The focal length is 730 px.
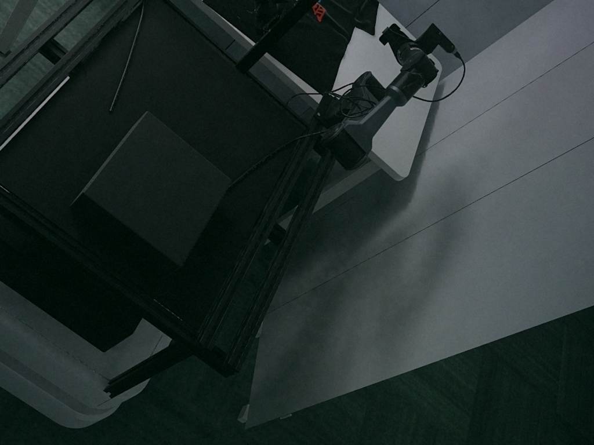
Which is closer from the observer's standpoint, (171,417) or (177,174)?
(177,174)

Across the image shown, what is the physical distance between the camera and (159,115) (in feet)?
5.245

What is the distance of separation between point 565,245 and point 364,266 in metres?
0.696

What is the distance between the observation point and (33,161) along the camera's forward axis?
136.6 cm

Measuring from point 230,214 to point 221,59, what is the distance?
0.429 m

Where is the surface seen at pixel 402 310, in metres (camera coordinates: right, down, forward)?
(0.273, 0.227, 1.879)

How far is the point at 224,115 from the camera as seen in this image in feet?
5.644

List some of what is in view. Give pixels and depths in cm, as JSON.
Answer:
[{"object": "wire", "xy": [138, 29], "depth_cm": 165.3}]

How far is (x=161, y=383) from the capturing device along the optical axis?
2.193 m

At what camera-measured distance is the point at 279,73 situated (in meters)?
1.944

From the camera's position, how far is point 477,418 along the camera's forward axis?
2.991 metres

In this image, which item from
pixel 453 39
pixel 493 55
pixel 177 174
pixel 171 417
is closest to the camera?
pixel 177 174

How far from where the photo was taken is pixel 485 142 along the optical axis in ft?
6.525

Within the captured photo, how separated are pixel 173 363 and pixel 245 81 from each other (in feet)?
2.374

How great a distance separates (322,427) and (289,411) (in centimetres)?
43.1

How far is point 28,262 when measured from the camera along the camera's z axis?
155.8 centimetres

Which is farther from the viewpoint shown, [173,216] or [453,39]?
[453,39]

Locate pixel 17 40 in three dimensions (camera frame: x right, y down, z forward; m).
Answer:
(-0.914, -0.596, 2.372)
